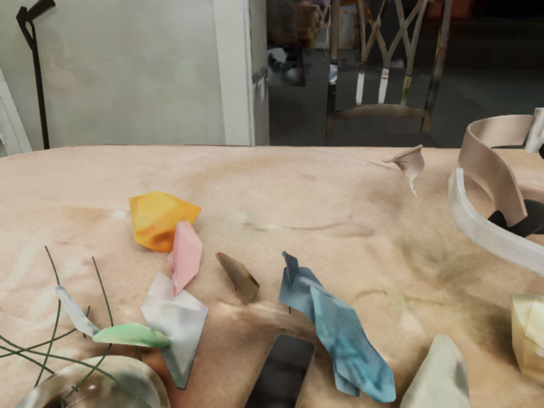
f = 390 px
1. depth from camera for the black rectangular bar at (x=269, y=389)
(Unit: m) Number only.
0.201
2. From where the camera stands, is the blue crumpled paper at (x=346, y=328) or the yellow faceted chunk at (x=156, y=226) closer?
blue crumpled paper
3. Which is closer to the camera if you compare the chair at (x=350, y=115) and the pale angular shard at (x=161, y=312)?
pale angular shard
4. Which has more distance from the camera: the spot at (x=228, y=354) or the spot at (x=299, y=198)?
spot at (x=299, y=198)
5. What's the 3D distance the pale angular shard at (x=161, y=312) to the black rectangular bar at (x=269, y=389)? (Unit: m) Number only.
0.104
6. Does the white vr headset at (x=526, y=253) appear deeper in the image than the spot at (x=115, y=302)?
No
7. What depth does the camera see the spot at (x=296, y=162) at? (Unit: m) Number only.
0.465
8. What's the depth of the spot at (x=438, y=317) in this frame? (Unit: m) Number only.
0.265
